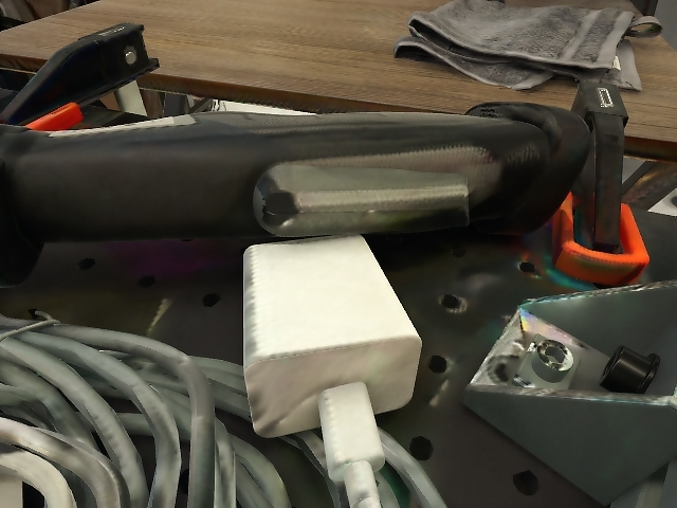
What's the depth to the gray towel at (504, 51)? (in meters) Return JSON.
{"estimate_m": 0.336}

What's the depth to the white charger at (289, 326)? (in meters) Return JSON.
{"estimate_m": 0.093}

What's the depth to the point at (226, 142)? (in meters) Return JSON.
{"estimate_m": 0.119}

